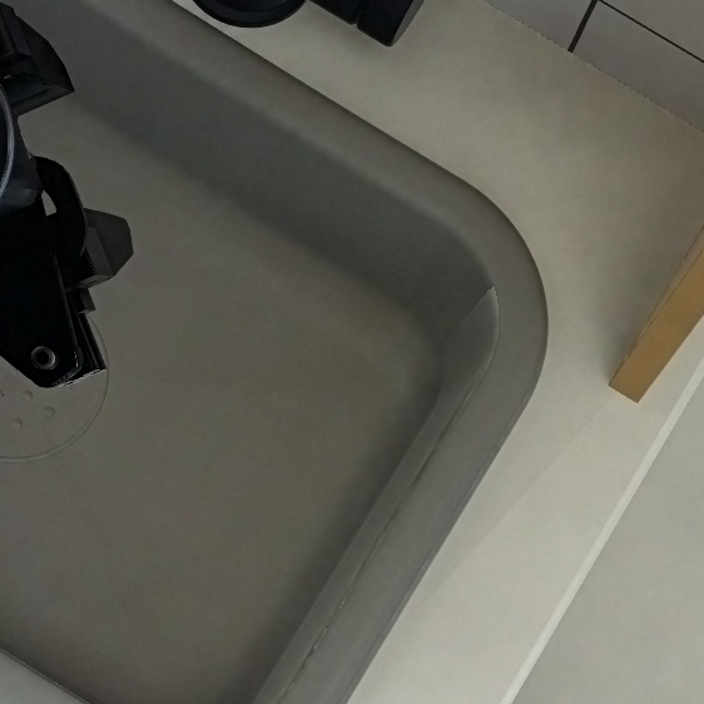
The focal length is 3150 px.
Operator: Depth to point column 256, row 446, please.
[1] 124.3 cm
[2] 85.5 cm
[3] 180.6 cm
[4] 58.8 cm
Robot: [2]
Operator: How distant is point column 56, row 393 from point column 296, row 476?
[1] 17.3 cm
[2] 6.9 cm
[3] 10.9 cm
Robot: [2]
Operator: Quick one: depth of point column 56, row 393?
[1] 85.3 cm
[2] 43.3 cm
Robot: [1]
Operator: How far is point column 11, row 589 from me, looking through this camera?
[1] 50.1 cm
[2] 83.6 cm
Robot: [2]
